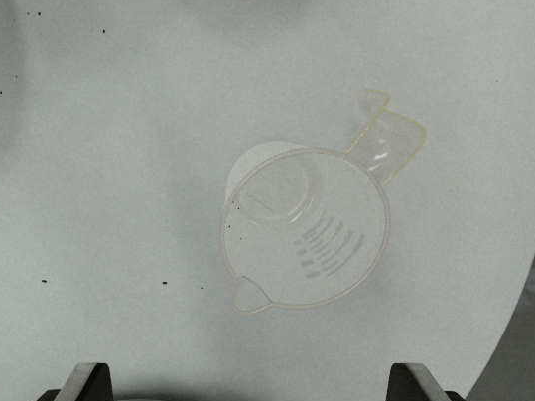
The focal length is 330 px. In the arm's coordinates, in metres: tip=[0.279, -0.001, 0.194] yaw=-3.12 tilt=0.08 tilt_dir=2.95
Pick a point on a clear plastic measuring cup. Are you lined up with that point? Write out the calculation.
Clear plastic measuring cup: at (329, 239)
Going straight down, the gripper lands at: (227, 211)
Offset right in the picture ≈ 0.063 m
Offset up in the picture ≈ -0.014 m
Picture right, in the arm's axes = (cos(yaw), sin(yaw)) = (cos(-3.12), sin(-3.12)) = (-1.000, -0.022)
Picture up, in the arm's axes = (-sin(yaw), cos(yaw)) = (0.022, -1.000)
Move = offset right · picture right + offset up · picture up = 0.063 · (-1.000, -0.022) + (-0.014) · (0.022, -1.000) = (-0.063, 0.013) m
New position = tip + move = (0.279, -0.001) + (-0.063, 0.013) = (0.216, 0.012) m
Length of the move = √((-0.063)² + 0.013²) = 0.064 m
Lined up (within 0.02 m)? 0.064 ≥ 0.02, so no
